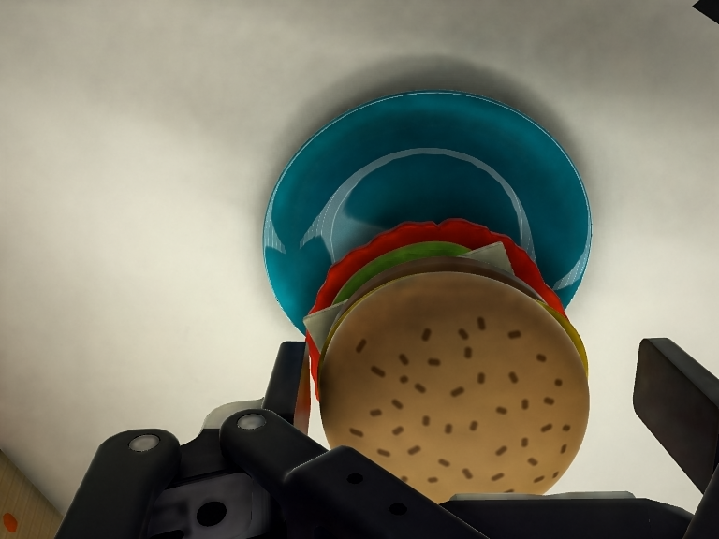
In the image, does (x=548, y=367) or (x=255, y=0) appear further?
(x=255, y=0)

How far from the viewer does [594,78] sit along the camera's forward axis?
6.65 inches

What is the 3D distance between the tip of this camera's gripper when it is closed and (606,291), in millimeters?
65

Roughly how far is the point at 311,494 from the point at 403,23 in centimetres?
12.3

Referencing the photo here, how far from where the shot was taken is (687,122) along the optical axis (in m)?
0.18

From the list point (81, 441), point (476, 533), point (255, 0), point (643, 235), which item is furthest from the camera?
point (81, 441)

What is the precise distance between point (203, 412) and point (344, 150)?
11.9cm

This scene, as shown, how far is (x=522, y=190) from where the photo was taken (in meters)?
0.18

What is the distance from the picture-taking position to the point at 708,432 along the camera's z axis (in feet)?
0.42

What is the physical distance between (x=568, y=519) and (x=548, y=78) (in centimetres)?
12.1

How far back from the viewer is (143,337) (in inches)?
8.36

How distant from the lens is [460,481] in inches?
5.52

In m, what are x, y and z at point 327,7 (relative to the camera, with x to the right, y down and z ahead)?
(-0.008, -0.068, 0.159)

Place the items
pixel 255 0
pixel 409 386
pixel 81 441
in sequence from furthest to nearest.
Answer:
pixel 81 441 → pixel 255 0 → pixel 409 386

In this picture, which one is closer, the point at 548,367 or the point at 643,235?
the point at 548,367

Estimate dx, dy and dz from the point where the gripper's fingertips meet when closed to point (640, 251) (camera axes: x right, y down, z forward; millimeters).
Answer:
(62, -29, 25)

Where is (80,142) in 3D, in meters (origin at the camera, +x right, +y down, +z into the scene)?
(-0.081, -0.037, 0.176)

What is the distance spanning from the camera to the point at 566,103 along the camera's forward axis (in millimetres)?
172

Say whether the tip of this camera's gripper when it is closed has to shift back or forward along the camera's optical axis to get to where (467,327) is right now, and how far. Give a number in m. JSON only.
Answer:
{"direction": "back", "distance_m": 0.038}

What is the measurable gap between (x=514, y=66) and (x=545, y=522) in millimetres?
121

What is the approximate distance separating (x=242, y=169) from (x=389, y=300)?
7.0cm

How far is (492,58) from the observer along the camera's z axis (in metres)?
0.17

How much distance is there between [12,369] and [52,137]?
0.306 ft

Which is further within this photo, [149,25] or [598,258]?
[598,258]

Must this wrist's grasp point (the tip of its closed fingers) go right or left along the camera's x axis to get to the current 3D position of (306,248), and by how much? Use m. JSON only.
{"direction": "left", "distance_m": 0.046}

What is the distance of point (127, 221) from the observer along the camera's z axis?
0.19m

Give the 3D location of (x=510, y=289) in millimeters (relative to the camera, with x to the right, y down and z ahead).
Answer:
(36, 5, 143)
